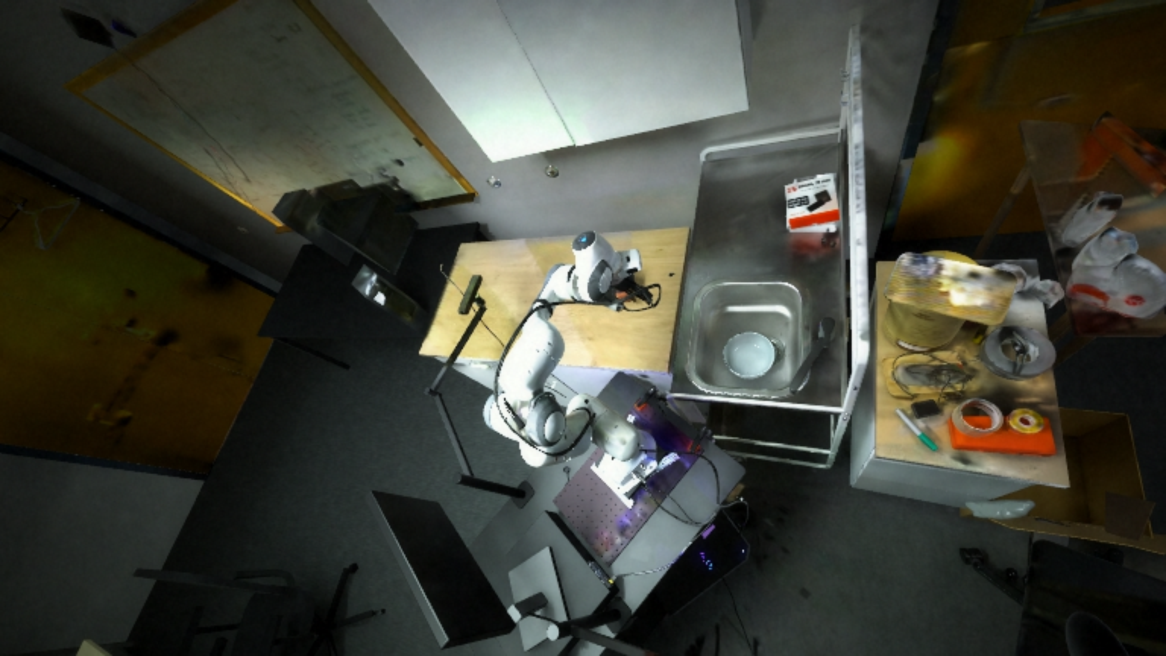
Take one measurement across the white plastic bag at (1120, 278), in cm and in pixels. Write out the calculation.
Physical size ≈ 21.0 cm
Edge pixels: (1109, 310), (1135, 236)
Size in the image = √((1135 − 1109)² + (310 − 236)²) = 78 px
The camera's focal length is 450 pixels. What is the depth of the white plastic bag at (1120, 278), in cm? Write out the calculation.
Depth = focal length × physical size ÷ size in the image = 450 × 21.0 ÷ 78 = 121.2 cm
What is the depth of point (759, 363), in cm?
165.4
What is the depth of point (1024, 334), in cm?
120.9
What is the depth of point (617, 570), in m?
1.48
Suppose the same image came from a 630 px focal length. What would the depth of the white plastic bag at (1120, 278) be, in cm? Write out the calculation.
Depth = focal length × physical size ÷ size in the image = 630 × 21.0 ÷ 78 = 169.6 cm
